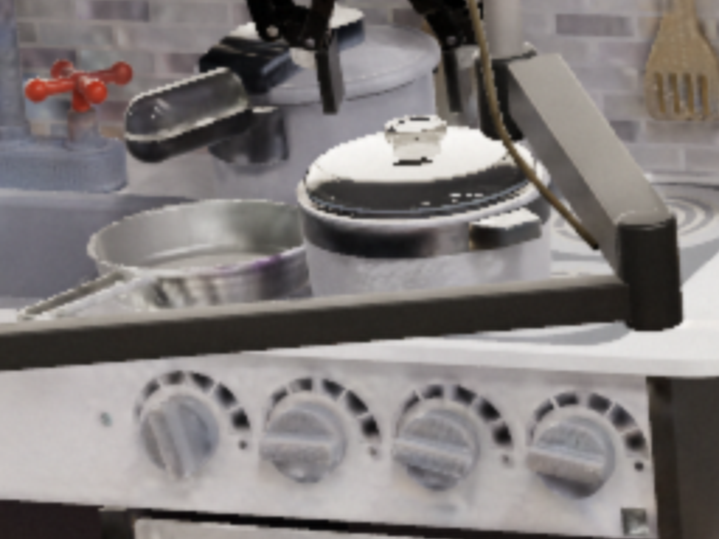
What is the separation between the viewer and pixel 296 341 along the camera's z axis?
2.795 metres

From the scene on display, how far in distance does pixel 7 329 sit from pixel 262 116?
84.0 cm

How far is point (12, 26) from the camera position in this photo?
3.784 metres

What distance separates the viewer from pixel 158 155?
141.58 inches

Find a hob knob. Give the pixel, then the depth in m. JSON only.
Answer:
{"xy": [186, 430], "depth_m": 3.565}

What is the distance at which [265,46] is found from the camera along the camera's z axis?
11.952ft

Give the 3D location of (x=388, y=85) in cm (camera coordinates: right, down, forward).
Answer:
(1.5, -9.4, 363.3)

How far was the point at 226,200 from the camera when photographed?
144.02 inches

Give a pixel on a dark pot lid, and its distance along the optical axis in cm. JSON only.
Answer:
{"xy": [380, 169], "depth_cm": 351.6}

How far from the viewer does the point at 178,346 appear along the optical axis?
279.6 centimetres

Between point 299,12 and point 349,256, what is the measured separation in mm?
123

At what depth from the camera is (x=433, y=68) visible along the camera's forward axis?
3.723 metres

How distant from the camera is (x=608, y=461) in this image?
3.478 metres

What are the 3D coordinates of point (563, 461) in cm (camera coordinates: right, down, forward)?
(9.9, 9.4, 347.5)
